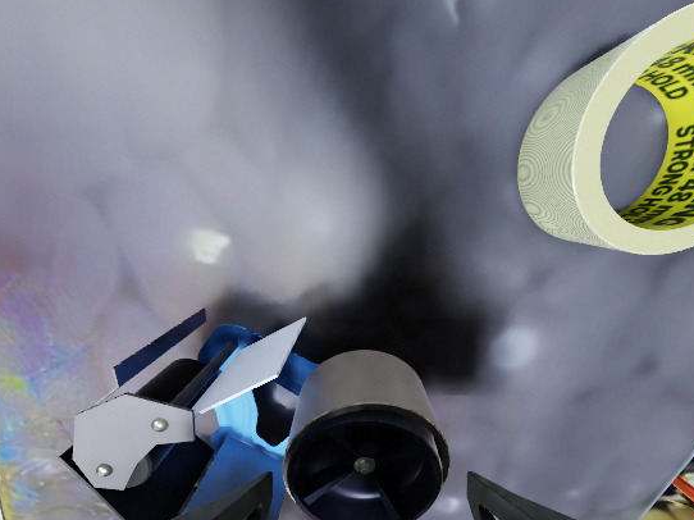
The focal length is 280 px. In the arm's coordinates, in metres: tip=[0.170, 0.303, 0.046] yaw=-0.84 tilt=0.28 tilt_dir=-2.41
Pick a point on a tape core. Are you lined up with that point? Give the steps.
Tape core: at (350, 377)
Going straight down, the gripper lands at: (369, 472)
Error right in the image ≈ -0.011 m
Error up in the image ≈ 0.049 m
Image right, in the arm's axes = (cos(yaw), sin(yaw)) = (cos(-0.84), sin(-0.84)) = (0.667, -0.745)
Image up, in the arm's axes = (-sin(yaw), cos(yaw)) = (0.745, 0.667)
Move = error right * image right + error up * image up = -0.011 * (0.667, -0.745) + 0.049 * (0.745, 0.667) = (0.029, 0.041) m
New position = tip + move = (0.170, 0.303) + (0.029, 0.041) = (0.199, 0.344) m
Distance to move = sqrt(0.029^2 + 0.041^2) = 0.050 m
Lined up (within 0.02 m)? 0.050 >= 0.02, so no
